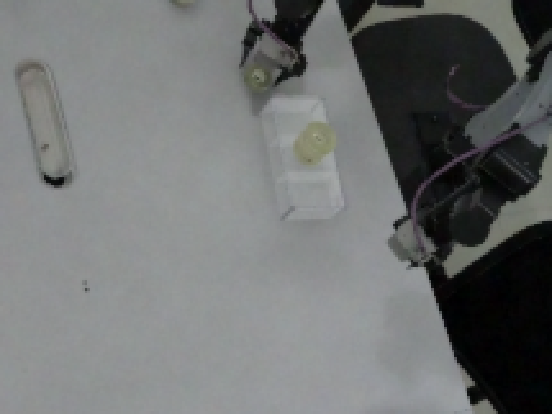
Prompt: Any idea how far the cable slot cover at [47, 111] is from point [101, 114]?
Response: around 0.09 m

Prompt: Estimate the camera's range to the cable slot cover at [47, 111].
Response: around 1.92 m

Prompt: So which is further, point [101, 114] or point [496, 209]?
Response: point [101, 114]

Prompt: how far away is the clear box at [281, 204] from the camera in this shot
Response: around 1.98 m

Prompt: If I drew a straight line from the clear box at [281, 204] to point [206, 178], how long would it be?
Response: around 0.13 m

